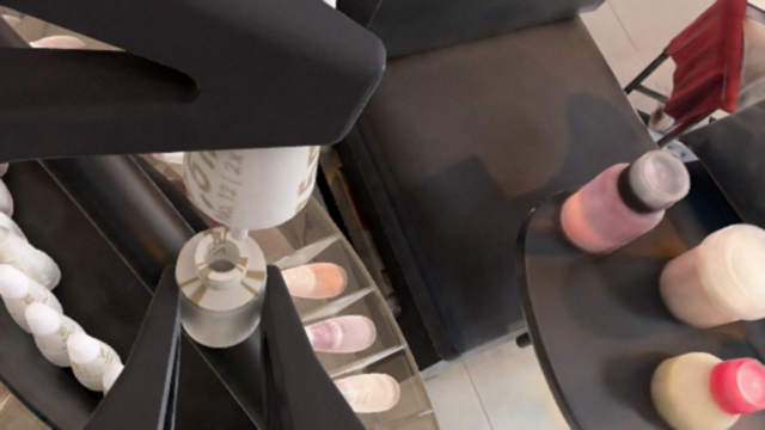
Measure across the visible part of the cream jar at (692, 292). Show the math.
Actual size ≈ 6.7 cm
Opposite edges: (674, 259), (711, 327)
Size in the image = sqrt((711 - 674)^2 + (327 - 259)^2) = 77 px
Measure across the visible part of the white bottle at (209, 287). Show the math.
Actual size ≈ 1.9 cm
Opposite edges: (178, 287), (265, 287)
Size in the image = 265 - 178 = 87 px
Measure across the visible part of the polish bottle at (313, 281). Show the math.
Actual size ≈ 2.1 cm
Opposite edges: (313, 264), (313, 298)
Size in the image = 298 - 264 = 34 px
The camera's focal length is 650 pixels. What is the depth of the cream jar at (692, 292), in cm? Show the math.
Depth = focal length * actual size / size in the image = 650 * 6.7 / 77 = 56.6 cm
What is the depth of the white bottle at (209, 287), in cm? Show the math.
Depth = focal length * actual size / size in the image = 650 * 1.9 / 87 = 14.2 cm
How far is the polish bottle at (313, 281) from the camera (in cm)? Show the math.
Depth = focal length * actual size / size in the image = 650 * 2.1 / 34 = 40.1 cm
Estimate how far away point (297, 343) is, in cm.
13.4
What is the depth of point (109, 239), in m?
0.183
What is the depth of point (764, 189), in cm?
59.3
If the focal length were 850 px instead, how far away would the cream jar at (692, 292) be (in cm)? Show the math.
Depth = focal length * actual size / size in the image = 850 * 6.7 / 77 = 74.0 cm
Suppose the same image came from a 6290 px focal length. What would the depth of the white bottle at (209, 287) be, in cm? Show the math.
Depth = focal length * actual size / size in the image = 6290 * 1.9 / 87 = 137.4 cm
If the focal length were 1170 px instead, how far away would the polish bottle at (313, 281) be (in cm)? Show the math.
Depth = focal length * actual size / size in the image = 1170 * 2.1 / 34 = 72.3 cm
